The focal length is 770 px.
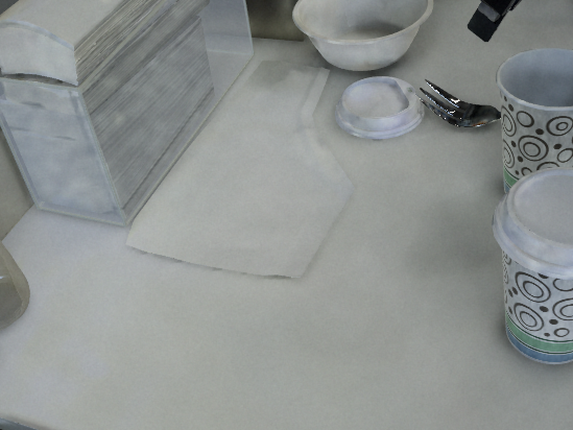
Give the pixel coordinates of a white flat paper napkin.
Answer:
(256, 216)

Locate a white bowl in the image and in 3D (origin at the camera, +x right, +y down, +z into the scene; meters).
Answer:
(344, 5), at (0.070, -0.250, 0.915)

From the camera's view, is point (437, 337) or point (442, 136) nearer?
point (437, 337)

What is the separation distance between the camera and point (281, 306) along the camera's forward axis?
0.620m

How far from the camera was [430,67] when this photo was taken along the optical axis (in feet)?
2.787

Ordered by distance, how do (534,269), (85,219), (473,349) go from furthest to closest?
(85,219), (473,349), (534,269)

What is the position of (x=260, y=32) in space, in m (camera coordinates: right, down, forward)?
(-0.032, -0.222, 0.932)

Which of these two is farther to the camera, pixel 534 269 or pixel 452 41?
pixel 452 41

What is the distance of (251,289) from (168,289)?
71 millimetres

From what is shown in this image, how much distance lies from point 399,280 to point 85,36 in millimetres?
319

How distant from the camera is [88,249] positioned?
693mm

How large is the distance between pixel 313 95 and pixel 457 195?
0.707ft

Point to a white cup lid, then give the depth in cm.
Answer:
(392, 111), 77.3 cm

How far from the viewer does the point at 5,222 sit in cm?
71.7

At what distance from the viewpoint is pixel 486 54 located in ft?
2.806

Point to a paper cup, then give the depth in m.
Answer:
[558,84], 0.655 m

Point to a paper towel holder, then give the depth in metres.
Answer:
(61, 152), 0.672 metres

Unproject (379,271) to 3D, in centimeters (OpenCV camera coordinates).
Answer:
(7.6, 4.7, 63.6)

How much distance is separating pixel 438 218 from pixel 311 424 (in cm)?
22.8

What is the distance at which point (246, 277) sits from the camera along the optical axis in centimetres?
64.7

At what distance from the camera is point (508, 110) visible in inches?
24.24

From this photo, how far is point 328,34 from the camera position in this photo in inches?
35.84
